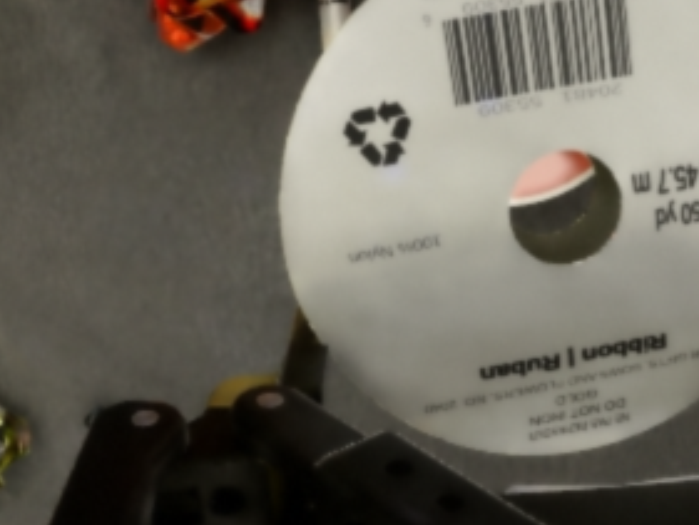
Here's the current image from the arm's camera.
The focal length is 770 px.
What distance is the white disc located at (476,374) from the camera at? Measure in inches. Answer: Measured from the camera, the white disc located at (476,374) is 5.5 in away.
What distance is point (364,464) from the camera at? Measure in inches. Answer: Measured from the camera, point (364,464) is 3.6 in away.
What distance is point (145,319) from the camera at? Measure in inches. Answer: Measured from the camera, point (145,319) is 11.7 in away.
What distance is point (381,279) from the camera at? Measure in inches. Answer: Measured from the camera, point (381,279) is 5.3 in away.
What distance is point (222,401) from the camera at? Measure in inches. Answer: Measured from the camera, point (222,401) is 4.9 in away.
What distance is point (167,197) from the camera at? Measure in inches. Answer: Measured from the camera, point (167,197) is 11.2 in away.
